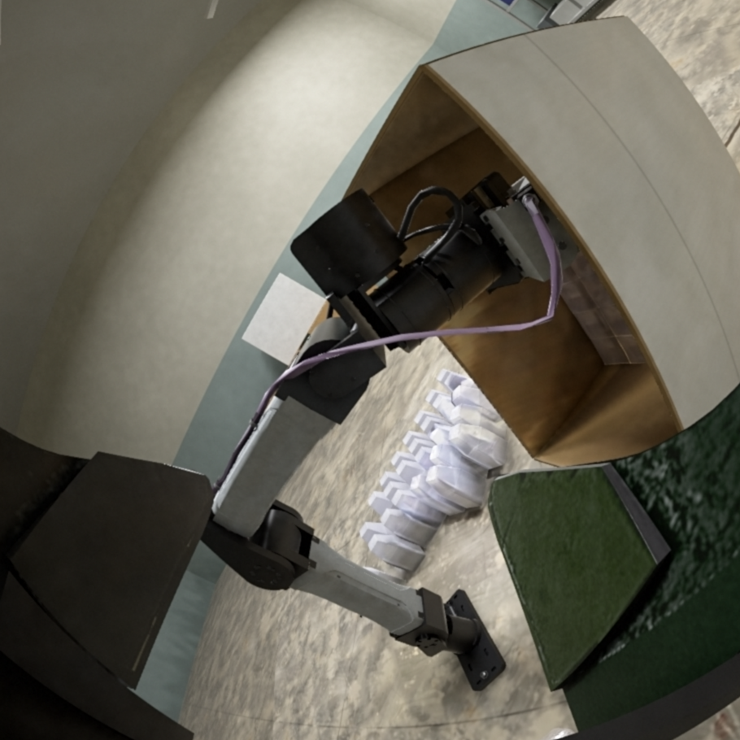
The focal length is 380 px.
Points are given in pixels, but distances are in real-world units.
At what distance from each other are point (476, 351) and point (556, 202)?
288 millimetres

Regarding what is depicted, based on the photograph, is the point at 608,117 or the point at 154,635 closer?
the point at 154,635

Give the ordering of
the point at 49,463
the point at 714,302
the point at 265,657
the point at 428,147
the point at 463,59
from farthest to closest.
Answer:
1. the point at 265,657
2. the point at 428,147
3. the point at 714,302
4. the point at 463,59
5. the point at 49,463

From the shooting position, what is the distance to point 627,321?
0.606 feet

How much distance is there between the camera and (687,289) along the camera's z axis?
0.20 m

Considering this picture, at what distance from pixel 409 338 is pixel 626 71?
31.7 cm

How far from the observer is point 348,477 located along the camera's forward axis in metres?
1.57

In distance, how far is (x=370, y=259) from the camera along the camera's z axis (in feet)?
0.86

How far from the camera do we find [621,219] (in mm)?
186

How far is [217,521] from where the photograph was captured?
1.165 feet

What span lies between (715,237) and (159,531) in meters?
0.41

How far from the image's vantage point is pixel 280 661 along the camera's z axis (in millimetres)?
1074

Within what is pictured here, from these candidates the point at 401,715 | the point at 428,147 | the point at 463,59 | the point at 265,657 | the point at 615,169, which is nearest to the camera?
the point at 463,59

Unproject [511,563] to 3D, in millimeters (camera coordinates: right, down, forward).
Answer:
(37, 51, 86)

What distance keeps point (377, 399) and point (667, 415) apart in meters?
1.50

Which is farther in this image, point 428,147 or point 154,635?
point 428,147

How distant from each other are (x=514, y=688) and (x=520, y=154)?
0.61 meters

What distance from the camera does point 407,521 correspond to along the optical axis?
0.77 metres

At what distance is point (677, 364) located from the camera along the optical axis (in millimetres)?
195

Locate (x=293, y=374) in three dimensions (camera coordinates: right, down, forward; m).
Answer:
(-0.058, 0.003, 0.285)

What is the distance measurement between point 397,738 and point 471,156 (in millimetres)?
970

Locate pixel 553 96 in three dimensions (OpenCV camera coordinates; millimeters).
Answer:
(117, -172, 179)
